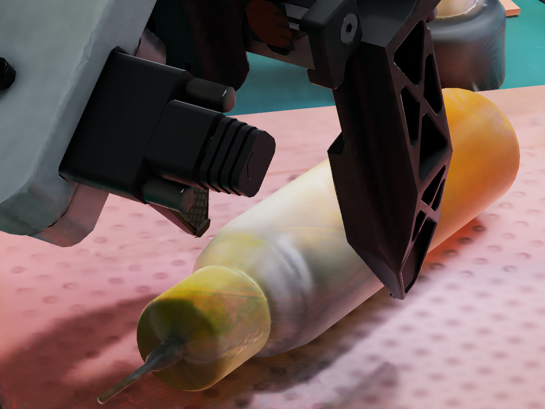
Judging by eye, the spot at (123,405) is four hundred forty millimetres from the camera.
The estimated distance from the bottle at pixel (281,297) to the spot at (253,403) is twenty-three millimetres.
The spot at (479,92) is more remote from the camera than the spot at (208,22) by two hundred nine millimetres.
Measured in 3D, the distance from the spot at (346,58) to the spot at (479,92) is two hundred seven millimetres.
Relative to the camera, the bottle at pixel (281,297) sits at a depth of four hundred forty-one millimetres.
